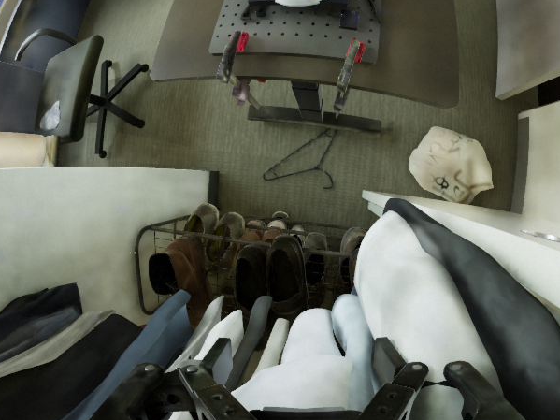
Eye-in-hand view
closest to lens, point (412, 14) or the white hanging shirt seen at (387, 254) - The white hanging shirt seen at (387, 254)
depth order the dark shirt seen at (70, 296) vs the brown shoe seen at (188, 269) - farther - The brown shoe
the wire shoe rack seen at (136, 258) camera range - 656 millimetres
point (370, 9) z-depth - 355 millimetres
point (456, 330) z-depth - 109 millimetres
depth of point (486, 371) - 79 millimetres
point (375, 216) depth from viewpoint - 1109 millimetres
